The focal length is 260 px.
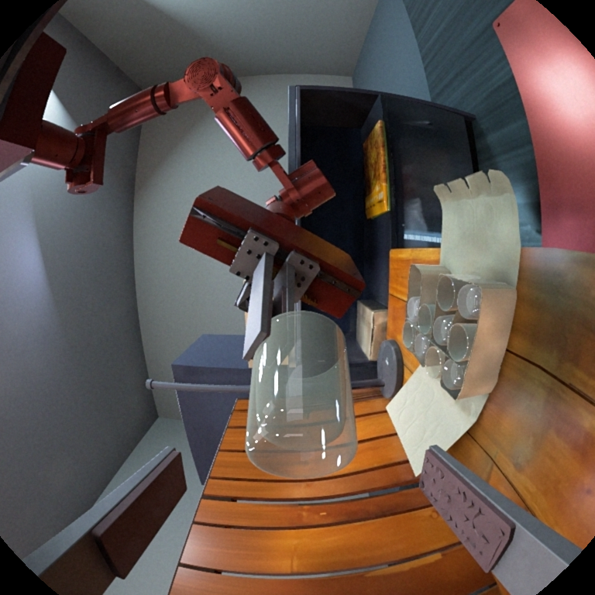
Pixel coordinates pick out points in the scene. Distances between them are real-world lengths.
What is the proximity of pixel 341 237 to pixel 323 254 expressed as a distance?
86.9 centimetres

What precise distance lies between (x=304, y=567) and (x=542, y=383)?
1.322 feet

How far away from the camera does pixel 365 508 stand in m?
0.343

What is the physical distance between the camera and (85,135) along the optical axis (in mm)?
345

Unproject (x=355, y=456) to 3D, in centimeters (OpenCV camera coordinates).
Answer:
(12.7, 34.6, 48.9)

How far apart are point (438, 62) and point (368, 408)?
1.562m

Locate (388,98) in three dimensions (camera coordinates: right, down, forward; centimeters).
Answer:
(31.3, -68.7, 68.5)

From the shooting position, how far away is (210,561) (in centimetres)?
24.5

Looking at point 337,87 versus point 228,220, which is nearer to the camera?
point 228,220

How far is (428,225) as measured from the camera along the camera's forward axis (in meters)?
0.754

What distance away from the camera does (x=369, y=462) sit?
1.518 feet

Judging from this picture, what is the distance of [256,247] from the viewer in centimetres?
19.4

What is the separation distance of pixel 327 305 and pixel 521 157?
0.859 m

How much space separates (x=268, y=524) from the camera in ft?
1.079

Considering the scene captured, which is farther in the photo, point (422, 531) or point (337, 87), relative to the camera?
point (337, 87)

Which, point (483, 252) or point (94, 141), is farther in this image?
point (94, 141)

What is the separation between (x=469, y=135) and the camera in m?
0.738
